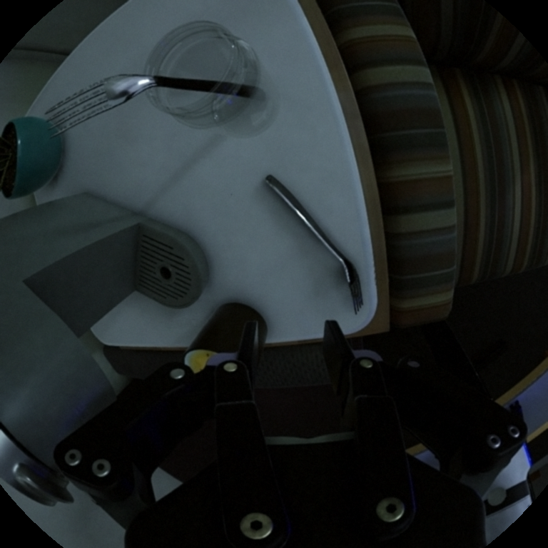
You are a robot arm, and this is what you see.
- what is the distance from camera to point (346, 39) minus the distance to the silver fork @ (117, 93)
- approximately 10.1 cm
- Can you tell how far the coffee maker drip tray @ (195, 247) is from the camera?
- approximately 27.7 cm
- Give me the range from the camera to the drip tray grate @ (166, 272).
- approximately 29.9 cm
